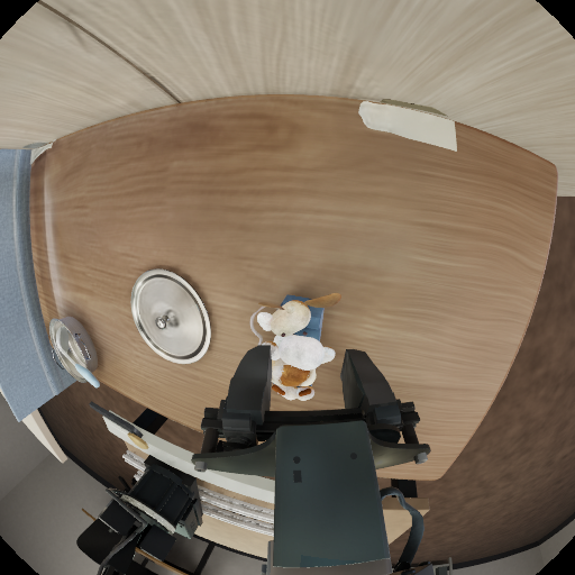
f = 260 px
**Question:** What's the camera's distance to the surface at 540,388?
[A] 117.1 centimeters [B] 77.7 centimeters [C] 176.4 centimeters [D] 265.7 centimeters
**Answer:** B

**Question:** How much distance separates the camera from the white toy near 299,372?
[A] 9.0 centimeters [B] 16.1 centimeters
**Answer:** B

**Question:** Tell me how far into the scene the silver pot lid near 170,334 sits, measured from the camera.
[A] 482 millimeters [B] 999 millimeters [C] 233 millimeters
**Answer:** C

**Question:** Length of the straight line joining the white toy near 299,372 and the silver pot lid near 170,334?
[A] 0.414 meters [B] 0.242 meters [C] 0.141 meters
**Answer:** C

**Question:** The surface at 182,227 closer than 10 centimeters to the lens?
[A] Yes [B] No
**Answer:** B

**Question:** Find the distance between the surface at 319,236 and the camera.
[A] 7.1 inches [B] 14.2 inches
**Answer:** A

